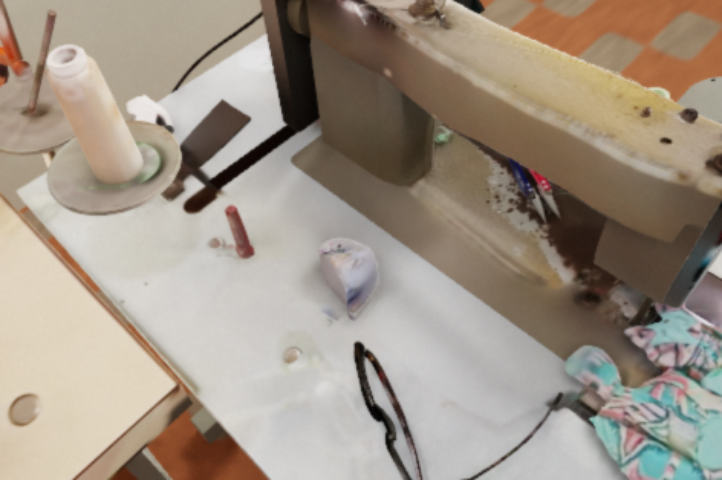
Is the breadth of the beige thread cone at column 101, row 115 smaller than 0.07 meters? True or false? true
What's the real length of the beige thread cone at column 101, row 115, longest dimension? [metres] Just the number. 0.116
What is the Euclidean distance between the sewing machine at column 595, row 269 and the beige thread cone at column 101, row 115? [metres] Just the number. 0.484
